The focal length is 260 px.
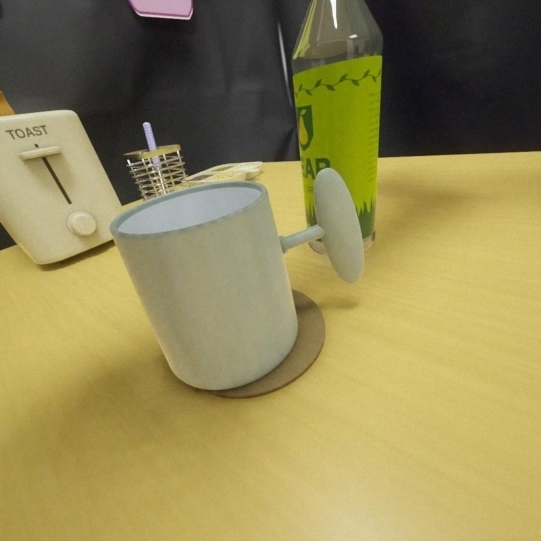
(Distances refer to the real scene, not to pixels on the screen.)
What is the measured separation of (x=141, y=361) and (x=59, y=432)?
0.172 feet

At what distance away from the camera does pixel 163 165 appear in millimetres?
761

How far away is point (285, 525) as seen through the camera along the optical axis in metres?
0.097

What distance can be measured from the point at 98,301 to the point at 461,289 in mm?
313

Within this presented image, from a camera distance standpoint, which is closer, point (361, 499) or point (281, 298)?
point (361, 499)

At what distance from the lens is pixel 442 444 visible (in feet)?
0.362

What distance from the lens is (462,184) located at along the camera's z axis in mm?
360

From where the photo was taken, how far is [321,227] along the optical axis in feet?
0.494

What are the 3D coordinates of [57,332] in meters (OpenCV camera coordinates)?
(-0.181, 0.053, 0.223)

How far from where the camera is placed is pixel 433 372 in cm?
13.8

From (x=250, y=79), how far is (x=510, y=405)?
3.705 ft

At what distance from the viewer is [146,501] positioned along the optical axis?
0.362 ft

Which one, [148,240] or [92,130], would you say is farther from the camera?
[92,130]

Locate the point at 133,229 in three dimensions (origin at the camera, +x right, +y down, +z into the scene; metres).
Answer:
(-0.076, -0.023, 0.146)

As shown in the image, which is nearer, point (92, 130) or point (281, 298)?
point (281, 298)

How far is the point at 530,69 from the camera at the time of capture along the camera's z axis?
69.5 cm

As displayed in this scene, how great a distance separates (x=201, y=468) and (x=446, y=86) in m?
1.136

